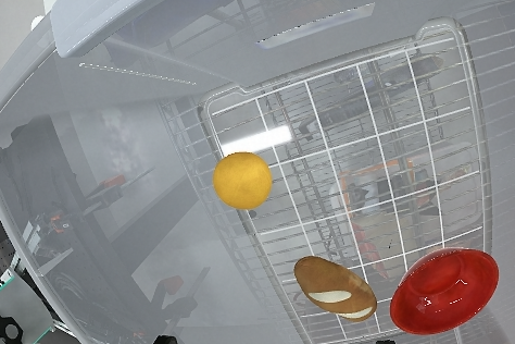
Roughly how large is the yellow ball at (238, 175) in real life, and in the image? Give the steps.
True size: about 6.3 cm
Edges: (221, 158), (263, 201)
Apparent size = sqrt((263 - 221)^2 + (201 - 158)^2) = 60 px
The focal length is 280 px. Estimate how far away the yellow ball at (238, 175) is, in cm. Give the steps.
Distance from the camera = focal length * true size / apparent size = 280 * 6.3 / 60 = 29.4 cm
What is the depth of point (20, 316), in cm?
32.3
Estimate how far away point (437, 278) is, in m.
0.352
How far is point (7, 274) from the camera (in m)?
0.379
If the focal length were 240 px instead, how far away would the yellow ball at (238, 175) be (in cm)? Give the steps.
Distance from the camera = focal length * true size / apparent size = 240 * 6.3 / 60 = 25.2 cm
